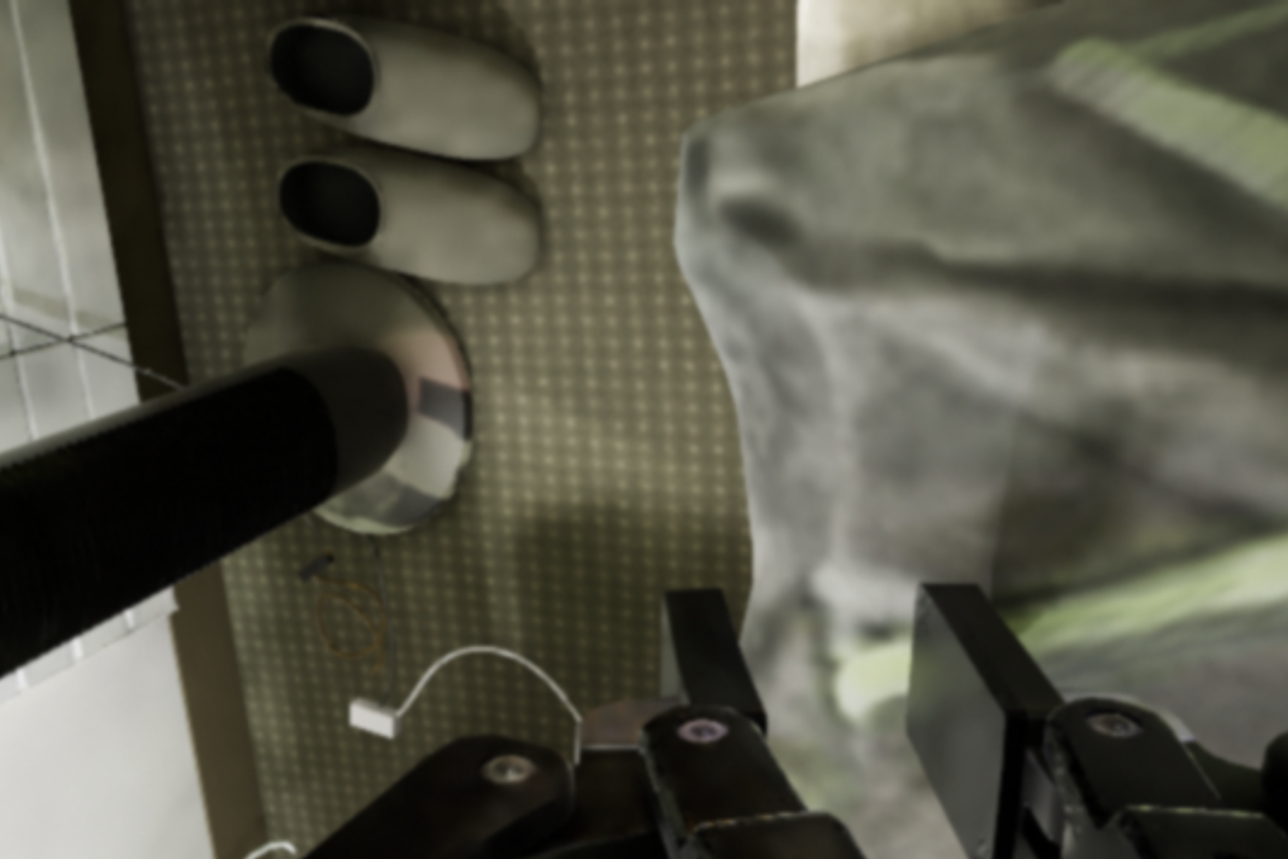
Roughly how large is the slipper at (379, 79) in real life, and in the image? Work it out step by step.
Real size ≈ 27.9 cm
Endpoints: (262, 52), (542, 117)
Size in pixels = √((542 - 262)² + (117 - 52)²) = 287 px
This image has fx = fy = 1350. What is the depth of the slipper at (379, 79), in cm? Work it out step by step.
Distance = focal length · real size / size in pixels = 1350 · 27.9 / 287 = 131.2 cm
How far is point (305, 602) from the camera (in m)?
1.57
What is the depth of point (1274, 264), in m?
0.15
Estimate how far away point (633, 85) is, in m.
1.22
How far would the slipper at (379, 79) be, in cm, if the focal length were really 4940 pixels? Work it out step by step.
Distance = focal length · real size / size in pixels = 4940 · 27.9 / 287 = 480.2 cm
